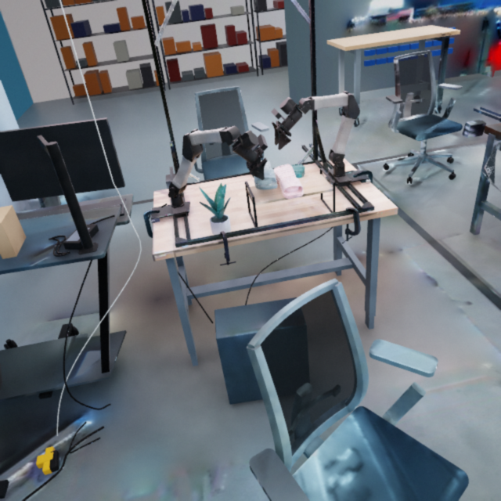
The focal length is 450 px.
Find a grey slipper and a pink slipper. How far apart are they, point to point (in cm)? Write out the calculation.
Grey slipper: at (274, 184), depth ≈ 214.8 cm
Pink slipper: at (290, 181), depth ≈ 216.2 cm
Offset across the image ≈ 8.1 cm
Depth offset = 216.2 - 214.8 = 1.4 cm
Total distance = √(offset across the image² + depth offset²) = √(8.1² + 1.4²) = 8.2 cm
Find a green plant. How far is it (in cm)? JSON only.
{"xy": [221, 219], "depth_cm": 219.6}
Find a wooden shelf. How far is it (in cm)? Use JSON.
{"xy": [319, 181], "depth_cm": 226.9}
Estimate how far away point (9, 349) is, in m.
2.756
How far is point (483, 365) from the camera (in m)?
2.427
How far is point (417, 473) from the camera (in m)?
1.489
